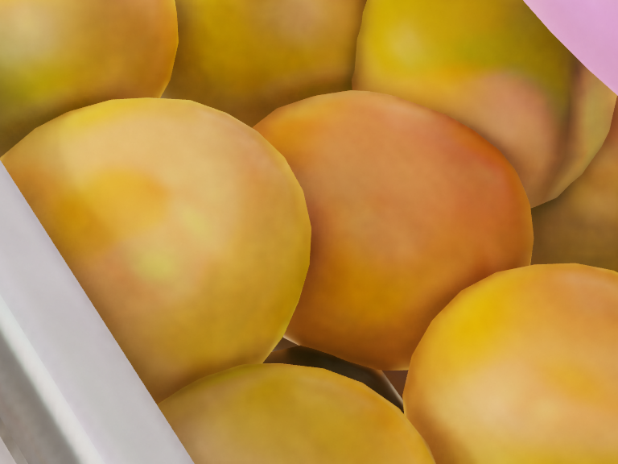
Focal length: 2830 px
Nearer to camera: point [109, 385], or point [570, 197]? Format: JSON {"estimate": "point [109, 385]"}
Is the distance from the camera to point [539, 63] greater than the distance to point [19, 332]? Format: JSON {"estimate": true}
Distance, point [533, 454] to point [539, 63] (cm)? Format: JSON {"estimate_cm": 9.1}
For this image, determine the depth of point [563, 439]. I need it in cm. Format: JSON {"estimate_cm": 49.9}
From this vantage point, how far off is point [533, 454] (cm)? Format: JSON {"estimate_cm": 50.0}
